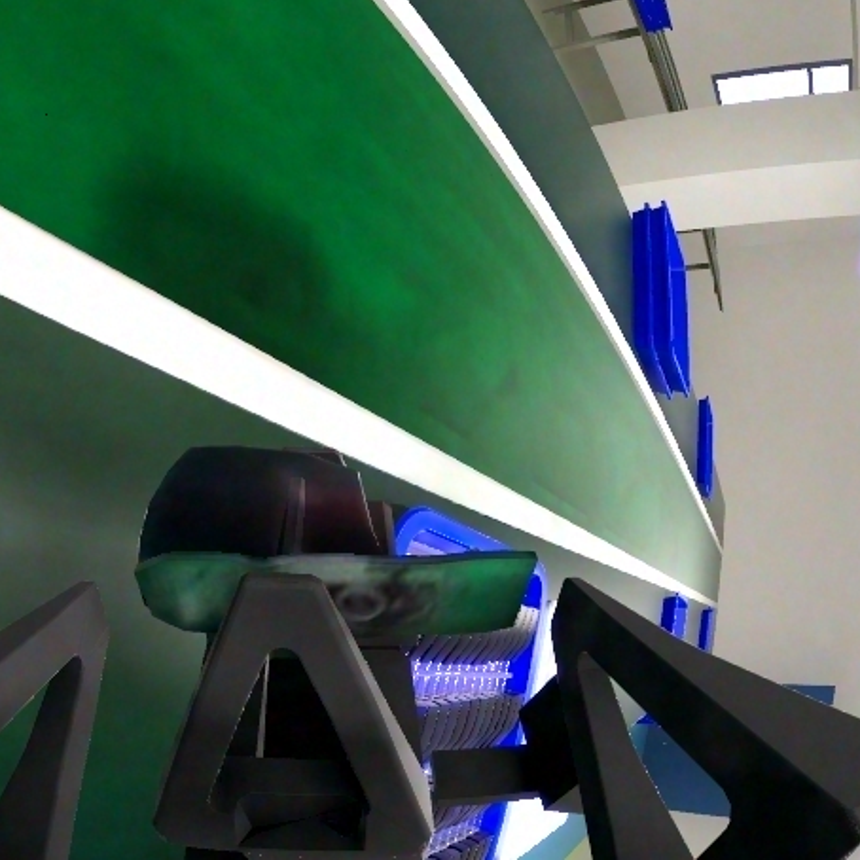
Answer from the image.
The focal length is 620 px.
**What's the approach-axis offset to the spot at pixel [334, 430] from the fingertips? Give it in mm. Number only.**
311

**how much distance between gripper fingers and the spot at pixel [269, 491]
Give it in mm. Number only.**
34

**From the wrist camera, does the spot at pixel [17, 250] show up left or right of the gripper?**
left

**Please estimate how far the spot at pixel [17, 250] lies ahead of the gripper tips along its pointing axis. Give it in mm. Number only.**
184

**In the tool frame, what's the up/down move from the current aim to the spot at pixel [17, 250]? Give it in mm. Number only. Positive means up.**
+39

